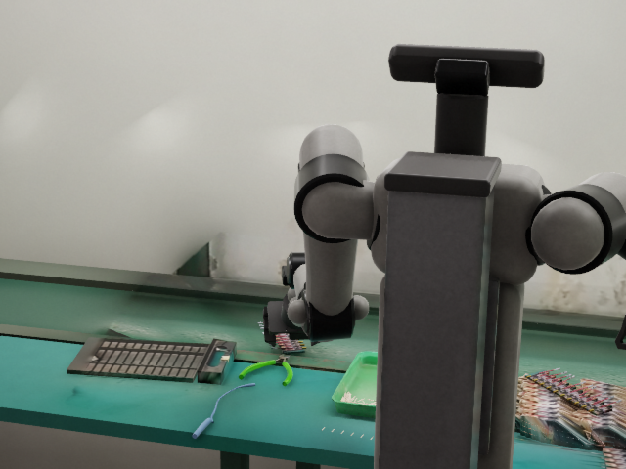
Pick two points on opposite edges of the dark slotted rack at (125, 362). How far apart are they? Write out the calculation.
True size ≈ 28.5 cm
Edge pixels: (78, 352), (231, 362)
Apparent size = √((231 − 78)² + (362 − 352)²) = 153 px
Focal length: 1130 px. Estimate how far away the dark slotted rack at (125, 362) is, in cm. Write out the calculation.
Distance from the camera = focal length × true size ÷ apparent size = 1130 × 28.5 ÷ 153 = 210.5 cm
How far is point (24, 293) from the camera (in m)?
2.407
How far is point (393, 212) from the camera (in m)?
1.178
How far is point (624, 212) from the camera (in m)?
1.286
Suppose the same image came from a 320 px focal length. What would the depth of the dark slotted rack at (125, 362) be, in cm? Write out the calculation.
Distance from the camera = focal length × true size ÷ apparent size = 320 × 28.5 ÷ 153 = 59.6 cm
